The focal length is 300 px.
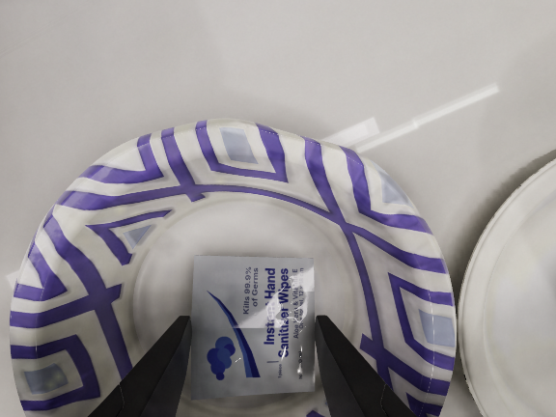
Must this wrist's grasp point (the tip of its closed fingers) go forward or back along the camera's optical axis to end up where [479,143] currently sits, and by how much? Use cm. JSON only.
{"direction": "forward", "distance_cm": 1.8}

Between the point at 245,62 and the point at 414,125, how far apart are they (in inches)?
3.03

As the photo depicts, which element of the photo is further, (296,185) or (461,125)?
(461,125)

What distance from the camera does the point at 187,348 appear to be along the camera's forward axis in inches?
4.25

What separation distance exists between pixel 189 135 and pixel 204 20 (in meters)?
0.065

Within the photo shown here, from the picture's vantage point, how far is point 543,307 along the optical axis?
143 mm

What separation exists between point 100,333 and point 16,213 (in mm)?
65

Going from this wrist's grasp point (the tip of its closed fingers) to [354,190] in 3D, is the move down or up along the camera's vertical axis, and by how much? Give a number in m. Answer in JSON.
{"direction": "up", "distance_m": 0.052}

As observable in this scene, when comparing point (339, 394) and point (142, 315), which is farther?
point (142, 315)

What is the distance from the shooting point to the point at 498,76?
133 millimetres

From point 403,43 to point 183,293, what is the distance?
143 millimetres

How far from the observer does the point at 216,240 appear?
0.421 feet

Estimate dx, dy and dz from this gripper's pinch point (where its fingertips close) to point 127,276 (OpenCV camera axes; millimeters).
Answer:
(-54, -17, 5)

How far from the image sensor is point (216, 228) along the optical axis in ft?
0.419

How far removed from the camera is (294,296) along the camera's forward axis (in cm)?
12.3

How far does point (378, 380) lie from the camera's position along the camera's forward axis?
86 millimetres

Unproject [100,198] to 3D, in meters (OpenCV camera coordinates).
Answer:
(-0.056, -0.003, 0.089)

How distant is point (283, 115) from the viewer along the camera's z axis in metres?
0.127

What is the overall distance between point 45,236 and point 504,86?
0.608 ft

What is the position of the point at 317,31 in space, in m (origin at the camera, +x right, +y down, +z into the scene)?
(0.016, -0.074, 0.125)

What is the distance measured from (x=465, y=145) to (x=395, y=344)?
0.291 feet

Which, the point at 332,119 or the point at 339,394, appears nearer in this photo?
the point at 339,394

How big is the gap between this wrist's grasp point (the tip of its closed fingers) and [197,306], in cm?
2.3

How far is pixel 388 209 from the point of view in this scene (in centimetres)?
9.7

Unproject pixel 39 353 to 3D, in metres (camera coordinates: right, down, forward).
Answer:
(-0.080, 0.049, 0.092)
